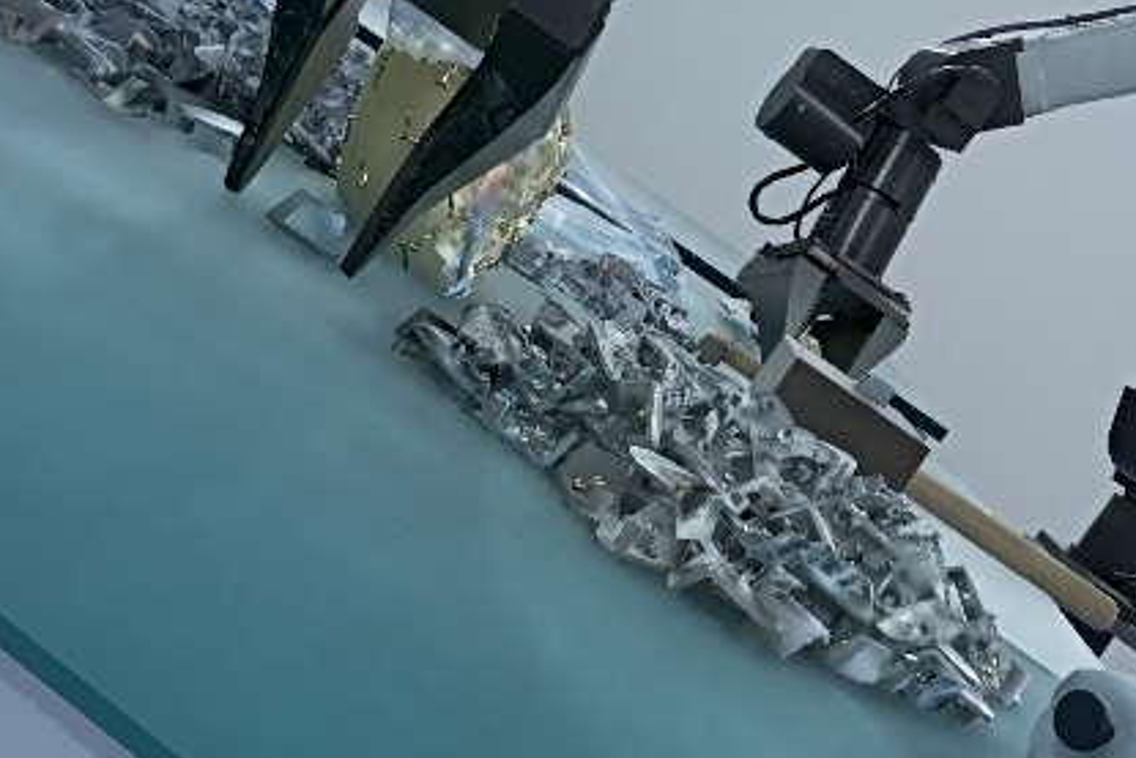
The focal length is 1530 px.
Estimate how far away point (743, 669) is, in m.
0.334
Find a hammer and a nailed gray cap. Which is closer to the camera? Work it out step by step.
Hammer: at (1099, 603), depth ~ 84.3 cm
Nailed gray cap: at (513, 433), depth ~ 39.1 cm
Depths: 39.1 < 84.3
Closer to the camera: nailed gray cap
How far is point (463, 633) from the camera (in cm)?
24.8
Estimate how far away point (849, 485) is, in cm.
51.6
